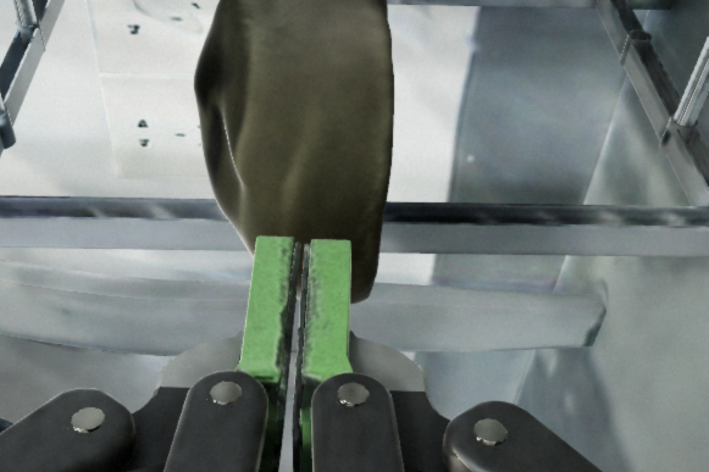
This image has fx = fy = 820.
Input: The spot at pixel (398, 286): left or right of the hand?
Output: Aligning the TCP with the spot at pixel (398, 286) requires a shift to the right.
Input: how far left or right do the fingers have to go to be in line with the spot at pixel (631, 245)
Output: Laterally, the spot at pixel (631, 245) lies away from the gripper tips by 12.7 centimeters to the right.
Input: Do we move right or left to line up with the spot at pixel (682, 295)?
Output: With the gripper as reference, the spot at pixel (682, 295) sits to the right.
